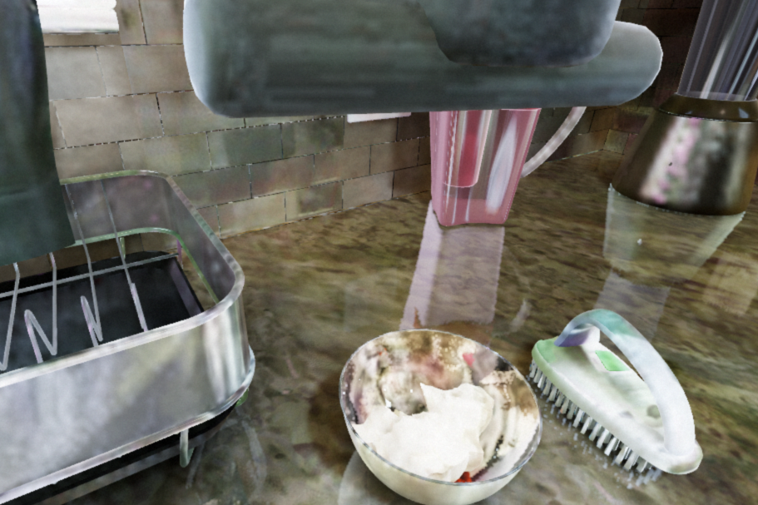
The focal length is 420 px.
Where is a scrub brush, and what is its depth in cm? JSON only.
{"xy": [631, 406], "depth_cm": 29.5}
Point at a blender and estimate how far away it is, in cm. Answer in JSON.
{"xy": [723, 151], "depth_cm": 62.9}
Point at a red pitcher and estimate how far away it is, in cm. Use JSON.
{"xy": [462, 179], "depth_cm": 57.8}
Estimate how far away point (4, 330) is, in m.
0.386
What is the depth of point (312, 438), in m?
0.305
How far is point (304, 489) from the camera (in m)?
0.272
